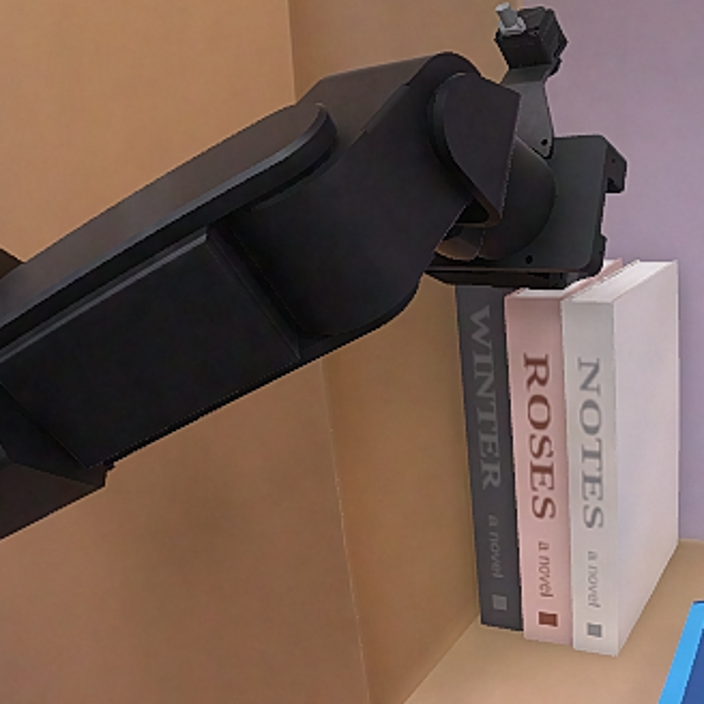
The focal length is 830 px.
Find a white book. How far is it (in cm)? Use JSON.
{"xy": [627, 318], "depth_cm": 47.9}
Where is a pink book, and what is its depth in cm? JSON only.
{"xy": [546, 591], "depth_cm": 52.3}
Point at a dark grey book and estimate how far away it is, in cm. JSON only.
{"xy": [499, 511], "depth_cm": 53.1}
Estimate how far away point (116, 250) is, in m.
0.256
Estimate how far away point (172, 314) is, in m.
0.267
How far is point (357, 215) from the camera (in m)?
0.266
